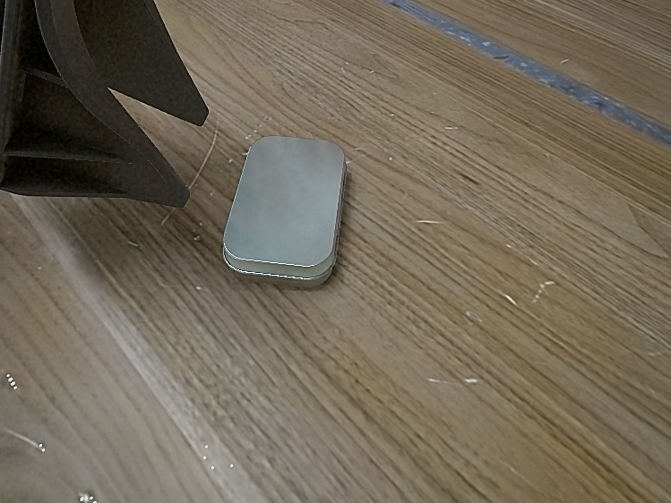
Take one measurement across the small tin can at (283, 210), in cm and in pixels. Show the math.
Real size ≈ 6.1 cm
Edges: (233, 204), (341, 217)
Size in the image = √((341 - 233)² + (217 - 204)²) = 109 px
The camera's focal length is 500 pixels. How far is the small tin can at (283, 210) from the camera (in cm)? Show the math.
Distance = focal length · real size / size in the image = 500 · 6.1 / 109 = 28.0 cm
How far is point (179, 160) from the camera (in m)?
0.335
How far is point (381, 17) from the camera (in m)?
0.448
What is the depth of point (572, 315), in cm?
26.6
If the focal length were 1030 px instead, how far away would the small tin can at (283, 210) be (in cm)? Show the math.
Distance = focal length · real size / size in the image = 1030 · 6.1 / 109 = 57.6 cm
